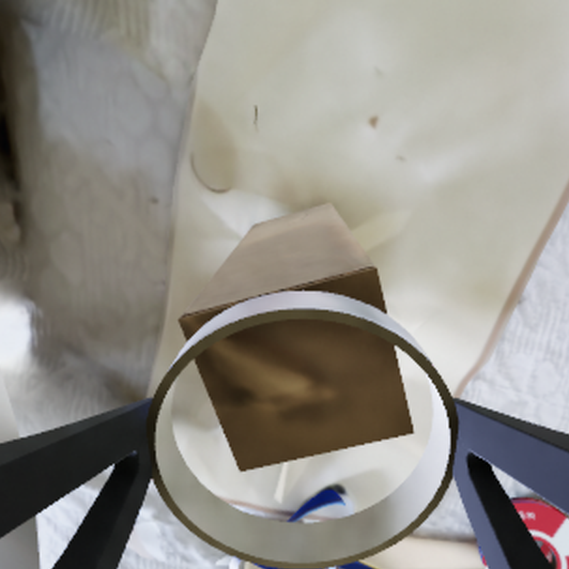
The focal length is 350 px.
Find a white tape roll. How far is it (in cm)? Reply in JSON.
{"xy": [338, 536], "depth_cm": 10.5}
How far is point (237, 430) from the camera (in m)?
0.12
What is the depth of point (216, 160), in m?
0.26
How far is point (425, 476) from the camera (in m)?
0.10
